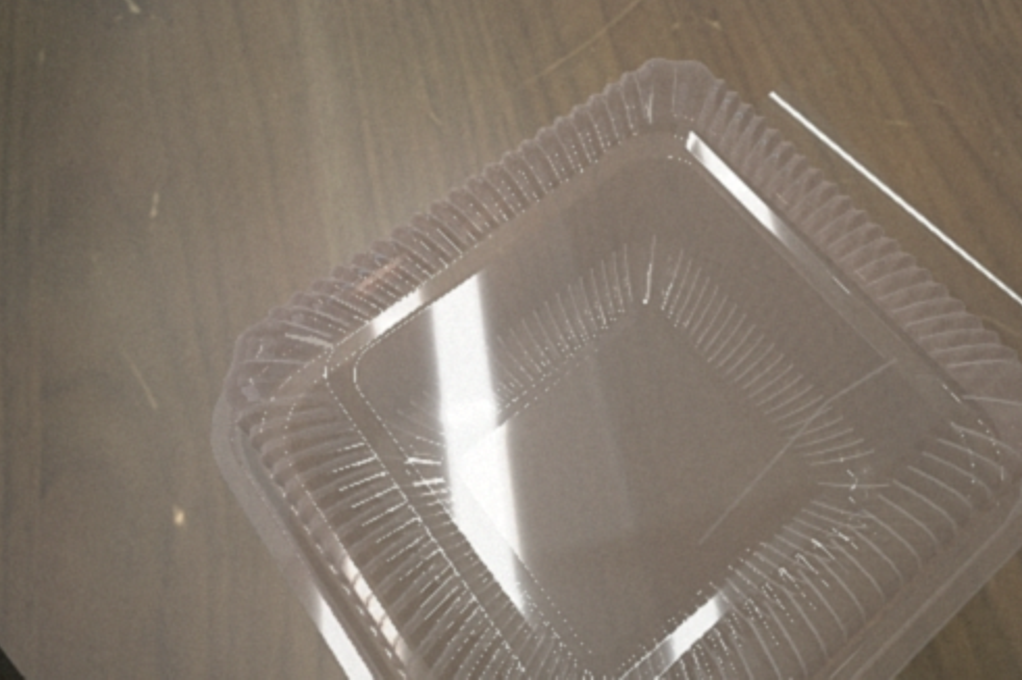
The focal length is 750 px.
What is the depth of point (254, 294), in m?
0.210
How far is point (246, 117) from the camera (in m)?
0.232
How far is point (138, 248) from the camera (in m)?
0.215
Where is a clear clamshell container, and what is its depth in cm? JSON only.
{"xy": [631, 464], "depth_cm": 10.8}
